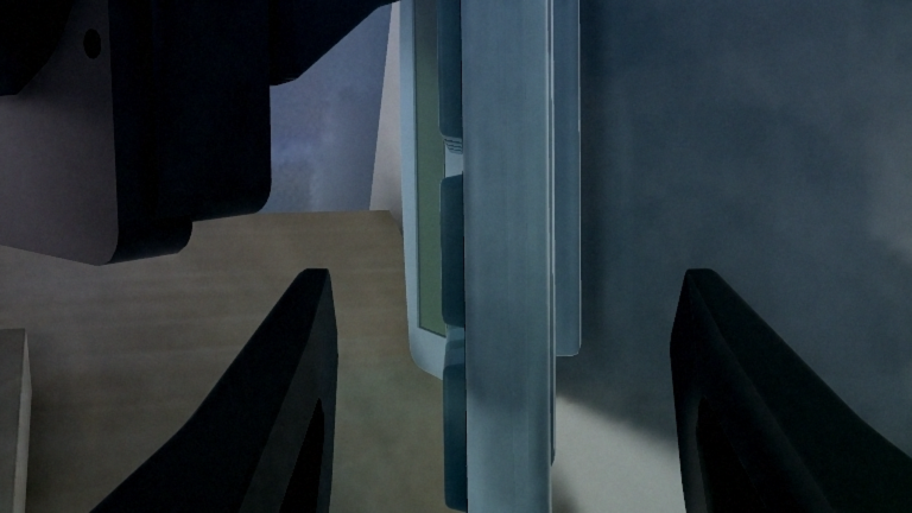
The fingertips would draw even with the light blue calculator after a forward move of 13 millimeters.
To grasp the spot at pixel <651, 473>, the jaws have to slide right.
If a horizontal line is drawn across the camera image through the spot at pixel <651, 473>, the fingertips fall above it.
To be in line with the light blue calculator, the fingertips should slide 6 millimeters to the left.
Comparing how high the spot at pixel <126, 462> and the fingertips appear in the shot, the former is lower.
